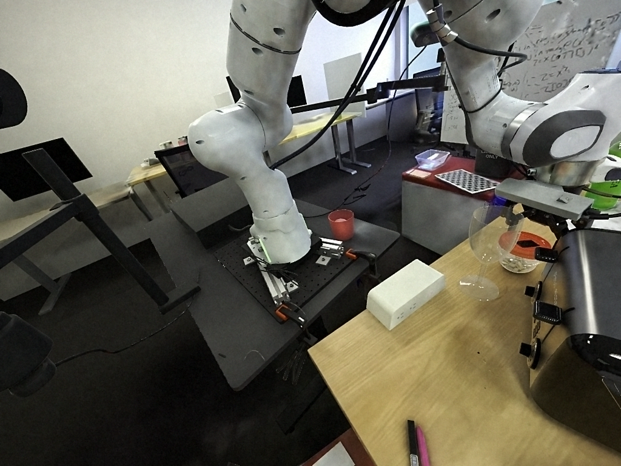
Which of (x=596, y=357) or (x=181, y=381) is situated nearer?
(x=596, y=357)

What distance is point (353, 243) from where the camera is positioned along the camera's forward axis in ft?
2.487

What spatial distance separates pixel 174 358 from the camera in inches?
57.12

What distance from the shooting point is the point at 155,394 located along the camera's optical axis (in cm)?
128.9

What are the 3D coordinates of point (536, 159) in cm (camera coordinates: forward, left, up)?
(38.3, -37.0, 12.1)

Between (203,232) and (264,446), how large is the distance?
3.113 ft

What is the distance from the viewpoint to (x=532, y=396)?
0.372 metres

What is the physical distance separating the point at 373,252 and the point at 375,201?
189.0cm

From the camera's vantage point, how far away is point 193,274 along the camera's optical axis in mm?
814

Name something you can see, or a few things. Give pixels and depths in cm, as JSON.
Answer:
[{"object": "red cup", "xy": [341, 233], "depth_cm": 75.9}, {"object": "white box", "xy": [402, 291], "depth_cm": 53.2}, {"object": "clear tub", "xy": [424, 157], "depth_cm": 163.2}, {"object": "clear wine glass", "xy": [489, 227], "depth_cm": 43.4}, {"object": "calibration board", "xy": [469, 181], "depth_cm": 126.1}]

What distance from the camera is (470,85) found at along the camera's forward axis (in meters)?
0.406

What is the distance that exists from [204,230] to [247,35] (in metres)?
0.705

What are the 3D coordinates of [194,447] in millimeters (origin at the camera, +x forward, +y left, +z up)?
(1053, 524, -966)

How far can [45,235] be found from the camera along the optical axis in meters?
0.417

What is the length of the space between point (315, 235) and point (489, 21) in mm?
639

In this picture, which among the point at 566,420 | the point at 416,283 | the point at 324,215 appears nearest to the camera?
the point at 566,420

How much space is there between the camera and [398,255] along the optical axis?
5.775 feet

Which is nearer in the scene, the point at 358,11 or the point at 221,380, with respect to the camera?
the point at 358,11
